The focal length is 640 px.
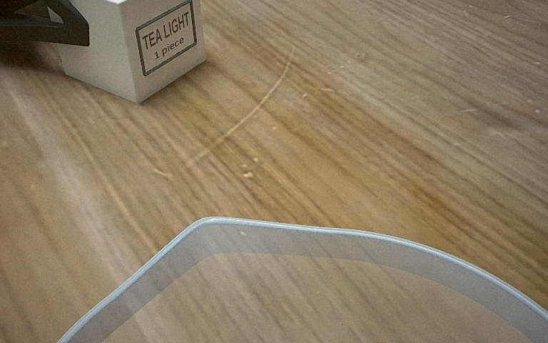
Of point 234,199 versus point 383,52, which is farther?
point 383,52

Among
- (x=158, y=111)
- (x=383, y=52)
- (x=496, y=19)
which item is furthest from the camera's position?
(x=496, y=19)

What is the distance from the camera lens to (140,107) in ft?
0.993

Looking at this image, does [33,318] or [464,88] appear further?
[464,88]

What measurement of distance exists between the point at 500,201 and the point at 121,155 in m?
0.155

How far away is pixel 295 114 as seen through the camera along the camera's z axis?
29.5 cm

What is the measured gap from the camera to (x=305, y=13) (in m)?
0.376

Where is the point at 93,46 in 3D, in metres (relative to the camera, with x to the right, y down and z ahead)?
(-0.084, -0.058, 0.300)

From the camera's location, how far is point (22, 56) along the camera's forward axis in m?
0.345

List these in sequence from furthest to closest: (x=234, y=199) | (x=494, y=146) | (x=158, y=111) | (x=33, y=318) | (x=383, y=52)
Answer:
(x=383, y=52) > (x=158, y=111) > (x=494, y=146) > (x=234, y=199) > (x=33, y=318)

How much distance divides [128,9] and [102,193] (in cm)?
8.2

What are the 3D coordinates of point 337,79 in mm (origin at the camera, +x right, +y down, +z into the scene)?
(32, -45, 317)

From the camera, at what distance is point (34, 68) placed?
33.4 centimetres

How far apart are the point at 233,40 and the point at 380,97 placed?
95mm

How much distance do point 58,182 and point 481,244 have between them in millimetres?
166

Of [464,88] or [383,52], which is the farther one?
[383,52]

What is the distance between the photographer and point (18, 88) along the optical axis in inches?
12.54

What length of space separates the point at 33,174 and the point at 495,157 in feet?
0.628

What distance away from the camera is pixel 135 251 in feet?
0.753

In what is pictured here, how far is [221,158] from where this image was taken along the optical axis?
0.271 m

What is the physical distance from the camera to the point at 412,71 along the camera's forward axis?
12.66 inches

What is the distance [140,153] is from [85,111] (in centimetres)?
4.7

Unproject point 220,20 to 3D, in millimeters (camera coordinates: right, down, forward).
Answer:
(-31, -87, 372)
